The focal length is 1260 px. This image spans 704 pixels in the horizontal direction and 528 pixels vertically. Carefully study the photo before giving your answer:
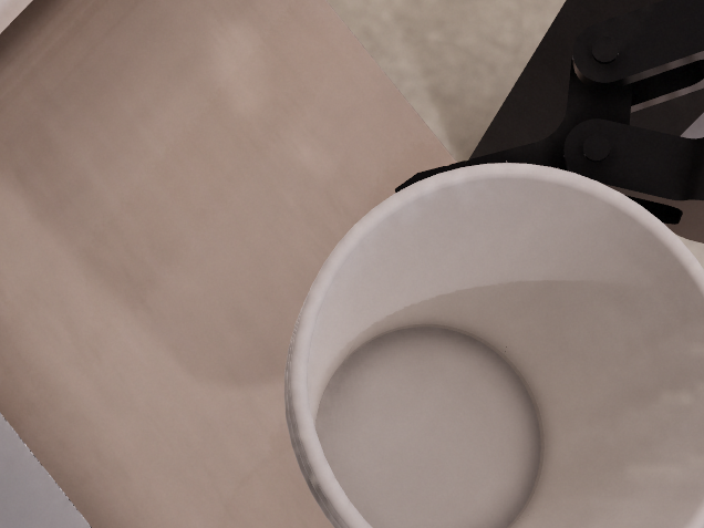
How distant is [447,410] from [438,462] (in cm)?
1.2

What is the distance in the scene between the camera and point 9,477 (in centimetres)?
30.0

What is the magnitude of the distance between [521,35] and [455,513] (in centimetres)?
118.7

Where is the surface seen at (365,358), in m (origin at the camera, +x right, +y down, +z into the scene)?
(0.003, 0.021, 0.282)

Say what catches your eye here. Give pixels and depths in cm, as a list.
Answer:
- white paper cup (550, 415): 27.6 cm

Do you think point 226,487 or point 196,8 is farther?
point 196,8

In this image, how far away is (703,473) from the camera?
0.673 feet

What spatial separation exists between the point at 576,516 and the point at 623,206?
0.223ft

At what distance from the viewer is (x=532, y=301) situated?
256mm

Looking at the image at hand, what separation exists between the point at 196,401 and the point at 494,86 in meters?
1.067

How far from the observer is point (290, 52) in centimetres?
40.0

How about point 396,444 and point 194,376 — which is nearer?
point 396,444

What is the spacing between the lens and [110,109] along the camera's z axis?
1.268 ft

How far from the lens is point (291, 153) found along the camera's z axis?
39.0 centimetres

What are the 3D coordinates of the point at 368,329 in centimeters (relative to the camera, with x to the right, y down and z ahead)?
(0.3, 1.4, 27.1)

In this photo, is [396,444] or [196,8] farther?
[196,8]

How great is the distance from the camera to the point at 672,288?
0.216 meters

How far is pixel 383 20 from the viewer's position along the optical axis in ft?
4.563
